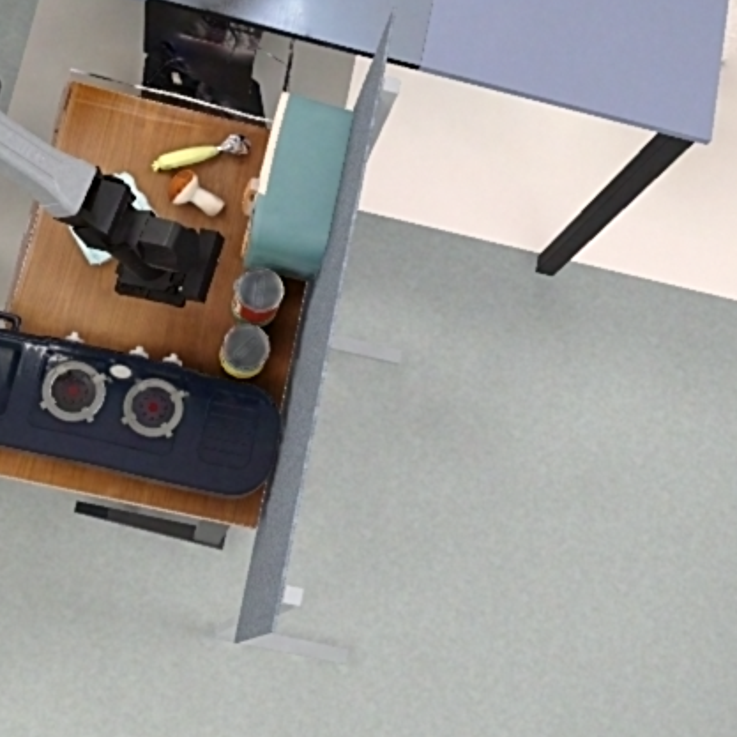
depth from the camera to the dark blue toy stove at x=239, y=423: 1.68 m
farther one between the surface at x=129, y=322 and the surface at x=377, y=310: The surface at x=377, y=310
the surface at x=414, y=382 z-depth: 2.51 m
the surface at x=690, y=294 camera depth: 2.67 m
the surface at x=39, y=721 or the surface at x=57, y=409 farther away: The surface at x=39, y=721
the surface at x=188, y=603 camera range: 2.31 m
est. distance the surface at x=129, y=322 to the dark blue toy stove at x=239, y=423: 0.22 m
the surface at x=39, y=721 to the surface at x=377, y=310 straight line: 1.04 m
